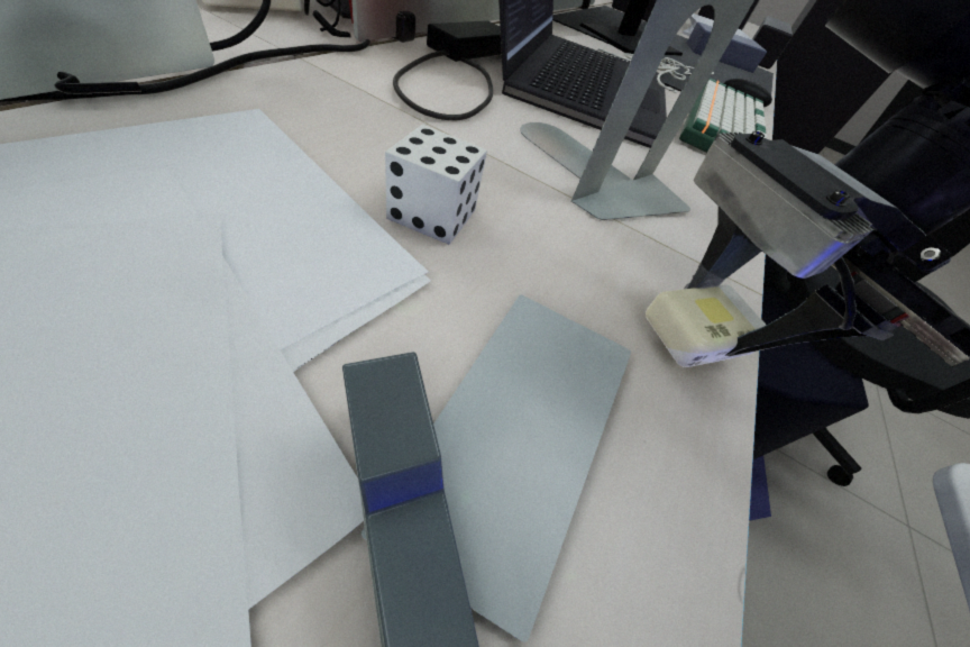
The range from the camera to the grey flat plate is 18.8 centimetres.
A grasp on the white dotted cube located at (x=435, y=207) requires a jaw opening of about 8.0 centimetres.
